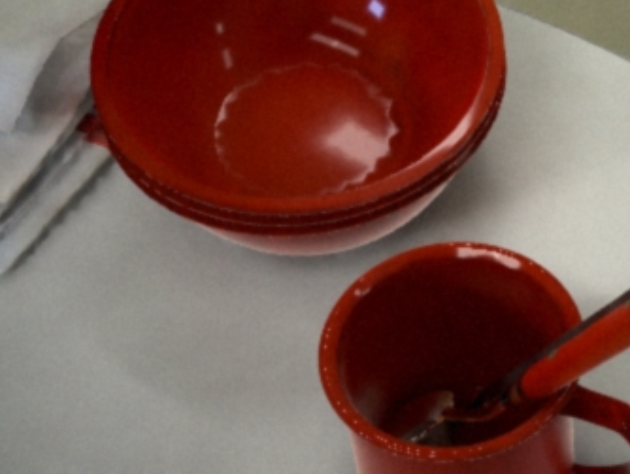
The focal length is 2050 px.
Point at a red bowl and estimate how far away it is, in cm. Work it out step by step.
Position in the image: (393, 84)
Endpoints: (91, 59), (503, 59)
Size in the image = 503 − 91 = 412 px
Actual size ≈ 16.2 cm
Depth = focal length × actual size / size in the image = 2050 × 16.2 / 412 = 80.6 cm
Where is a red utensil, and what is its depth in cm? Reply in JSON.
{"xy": [627, 318], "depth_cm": 63.3}
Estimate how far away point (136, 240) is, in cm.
84.1
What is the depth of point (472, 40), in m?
0.832
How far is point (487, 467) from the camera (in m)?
0.689
